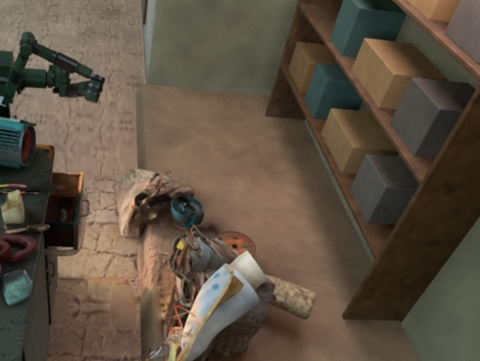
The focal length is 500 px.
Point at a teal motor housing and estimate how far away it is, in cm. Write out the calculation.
Pixel: (11, 138)
Edge pixels: (0, 165), (8, 118)
Apparent span = sqrt((8 - 0)**2 + (165 - 118)**2) = 48 px
Physical span ~ 20.4 cm
Distance from the camera = focal length * physical span / apparent span = 500 * 20.4 / 48 = 212.5 cm
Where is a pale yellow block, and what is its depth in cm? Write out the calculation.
Pixel: (8, 209)
Edge pixels: (12, 190), (12, 223)
Apparent span = 223 - 190 = 33 px
Physical span ~ 12.7 cm
Distance from the camera = focal length * physical span / apparent span = 500 * 12.7 / 33 = 192.4 cm
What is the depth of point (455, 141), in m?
2.051
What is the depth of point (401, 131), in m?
2.462
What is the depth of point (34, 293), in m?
1.865
